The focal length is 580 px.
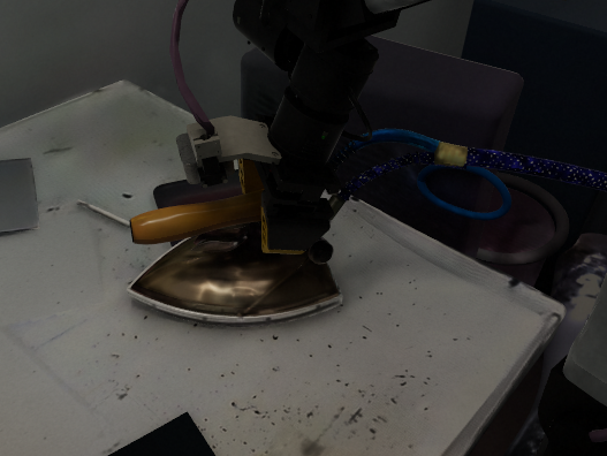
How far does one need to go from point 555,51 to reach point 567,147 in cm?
21.8

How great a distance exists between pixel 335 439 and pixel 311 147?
0.244 metres

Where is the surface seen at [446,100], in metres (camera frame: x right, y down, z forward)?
(0.211, -0.188, 0.871)

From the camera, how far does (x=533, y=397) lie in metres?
1.433

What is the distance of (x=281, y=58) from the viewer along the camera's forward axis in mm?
481

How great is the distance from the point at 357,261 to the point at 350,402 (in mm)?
181

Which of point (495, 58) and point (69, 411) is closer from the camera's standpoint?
point (69, 411)

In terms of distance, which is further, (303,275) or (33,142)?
(33,142)

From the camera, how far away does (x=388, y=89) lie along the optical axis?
0.897 metres

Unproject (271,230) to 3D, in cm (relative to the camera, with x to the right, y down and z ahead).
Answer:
(-2.7, 0.2, 49.0)

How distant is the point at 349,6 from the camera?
37.9cm

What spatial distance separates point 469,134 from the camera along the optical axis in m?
0.879

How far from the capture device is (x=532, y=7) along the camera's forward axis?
49.80 inches

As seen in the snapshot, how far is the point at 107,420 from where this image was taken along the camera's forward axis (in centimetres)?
49.1

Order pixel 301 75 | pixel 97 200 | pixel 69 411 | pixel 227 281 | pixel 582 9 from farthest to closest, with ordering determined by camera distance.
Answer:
pixel 582 9 → pixel 97 200 → pixel 227 281 → pixel 69 411 → pixel 301 75

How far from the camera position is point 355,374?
1.760 feet

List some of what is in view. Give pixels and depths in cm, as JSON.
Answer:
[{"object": "clothes iron", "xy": [226, 235], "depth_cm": 59.1}, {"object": "gray card", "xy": [5, 202], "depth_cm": 70.1}]

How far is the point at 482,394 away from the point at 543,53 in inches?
38.12
